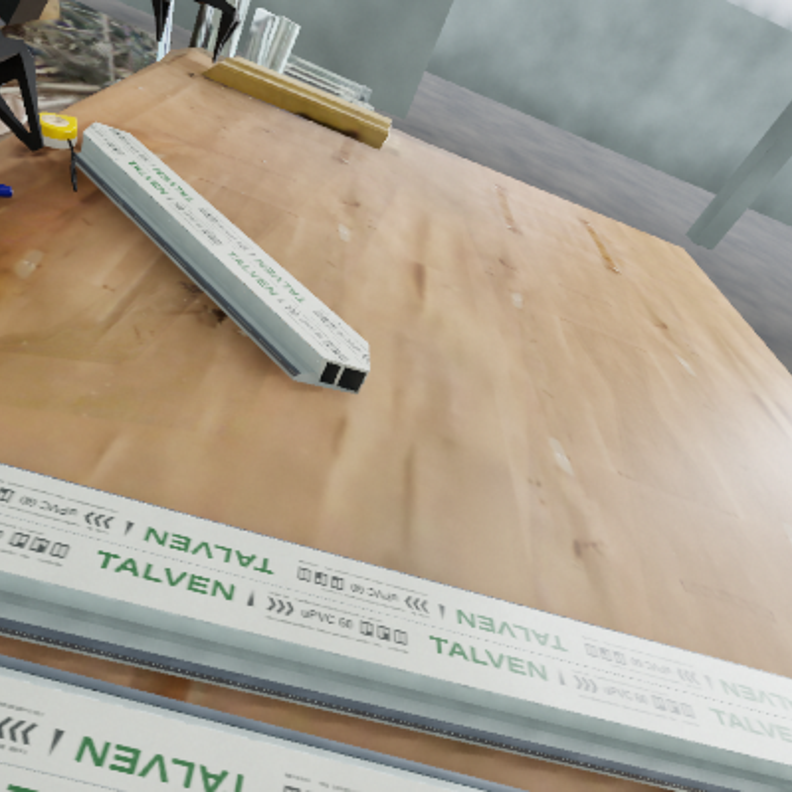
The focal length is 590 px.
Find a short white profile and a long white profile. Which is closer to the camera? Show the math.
Short white profile: pixel (305, 329), depth ≈ 67.3 cm
Long white profile: pixel (715, 715), depth ≈ 46.2 cm
Compare the depths: 46.2 < 67.3
Closer to the camera: long white profile
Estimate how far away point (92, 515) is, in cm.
41.1
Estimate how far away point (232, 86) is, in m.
1.40
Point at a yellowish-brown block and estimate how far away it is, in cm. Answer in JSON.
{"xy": [244, 72], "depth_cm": 138.7}
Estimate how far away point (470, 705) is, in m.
0.43
